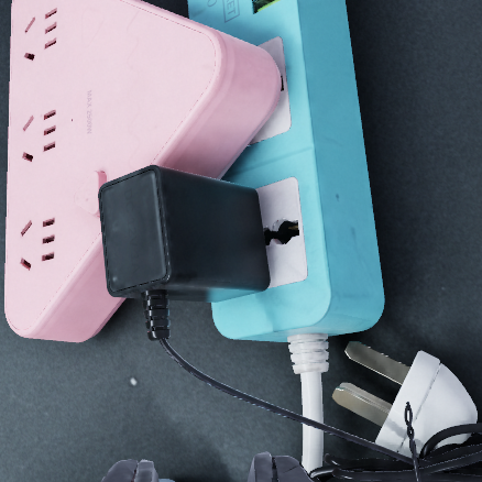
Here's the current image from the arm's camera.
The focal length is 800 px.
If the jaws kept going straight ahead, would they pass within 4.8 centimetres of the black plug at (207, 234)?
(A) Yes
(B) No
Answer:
(A)
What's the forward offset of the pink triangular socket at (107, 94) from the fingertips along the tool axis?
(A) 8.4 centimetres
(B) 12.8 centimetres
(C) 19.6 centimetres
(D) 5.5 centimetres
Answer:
(C)
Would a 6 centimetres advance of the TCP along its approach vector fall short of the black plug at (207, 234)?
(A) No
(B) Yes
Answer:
(B)
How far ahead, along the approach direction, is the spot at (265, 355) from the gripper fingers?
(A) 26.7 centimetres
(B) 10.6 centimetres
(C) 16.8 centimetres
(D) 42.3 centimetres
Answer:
(C)
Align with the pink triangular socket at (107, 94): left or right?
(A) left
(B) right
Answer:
(A)
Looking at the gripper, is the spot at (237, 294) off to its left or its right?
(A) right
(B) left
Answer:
(A)
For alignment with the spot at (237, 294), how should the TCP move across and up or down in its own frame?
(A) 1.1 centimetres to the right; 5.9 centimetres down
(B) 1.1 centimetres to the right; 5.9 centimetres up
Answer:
(A)
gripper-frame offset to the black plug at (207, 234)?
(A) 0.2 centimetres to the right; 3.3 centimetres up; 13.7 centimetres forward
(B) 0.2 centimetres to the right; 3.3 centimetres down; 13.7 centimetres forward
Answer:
(B)
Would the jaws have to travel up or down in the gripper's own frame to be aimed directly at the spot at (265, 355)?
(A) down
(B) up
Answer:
(A)
